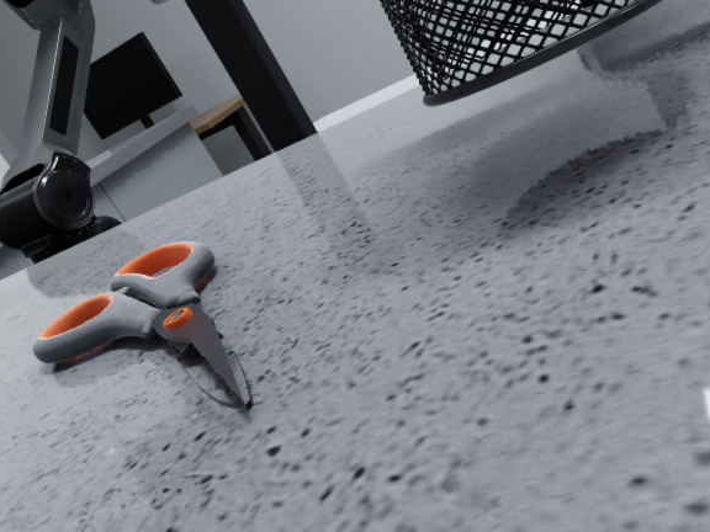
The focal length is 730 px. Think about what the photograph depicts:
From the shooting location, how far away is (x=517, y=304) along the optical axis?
0.152 meters

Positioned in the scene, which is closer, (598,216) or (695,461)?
(695,461)

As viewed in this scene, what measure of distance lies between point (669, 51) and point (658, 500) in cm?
20.6

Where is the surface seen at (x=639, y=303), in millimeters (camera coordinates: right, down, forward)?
(52, 7, 129)

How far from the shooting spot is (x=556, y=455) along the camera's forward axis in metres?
0.107

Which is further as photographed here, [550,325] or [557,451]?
[550,325]

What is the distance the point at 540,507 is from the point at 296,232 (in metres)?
0.207

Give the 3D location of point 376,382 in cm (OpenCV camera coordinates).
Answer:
(0.5, 2.5, 15.4)

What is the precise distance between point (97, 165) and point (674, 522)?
6.019 ft

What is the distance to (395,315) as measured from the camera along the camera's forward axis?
178 mm

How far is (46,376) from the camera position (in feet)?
0.975

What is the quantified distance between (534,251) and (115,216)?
1768mm

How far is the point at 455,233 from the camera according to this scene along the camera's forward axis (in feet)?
0.672

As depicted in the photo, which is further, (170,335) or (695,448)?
(170,335)

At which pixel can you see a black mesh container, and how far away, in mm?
(489,75), 193 mm

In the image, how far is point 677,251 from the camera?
0.137 meters

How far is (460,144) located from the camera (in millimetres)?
284

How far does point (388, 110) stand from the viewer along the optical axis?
0.431 meters
